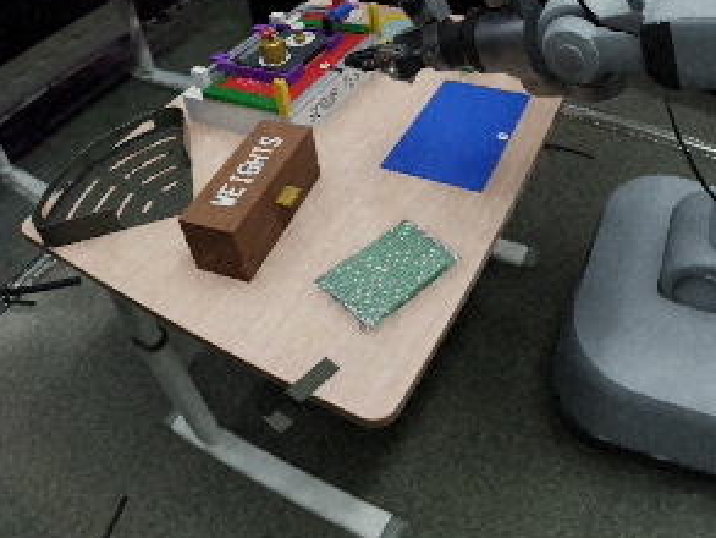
A string stretched from the slotted corner shelf tray @ (98, 226) to the blue panel @ (450, 128) would measure 0.491 meters.
The distance separating the case @ (240, 233) and the point at (397, 172) is roughly 0.242 meters.
From the camera, the tester @ (216, 108) is more distant than the slotted corner shelf tray @ (98, 226) by 0.122 meters.
Between the case @ (240, 233) and the blue panel @ (450, 128), the more distant from the lens is the blue panel.
The point at (397, 172) lies at roughly 0.753 meters from the camera.
Relative to the camera, the point at (546, 116) sits at a depth of 0.803 meters.
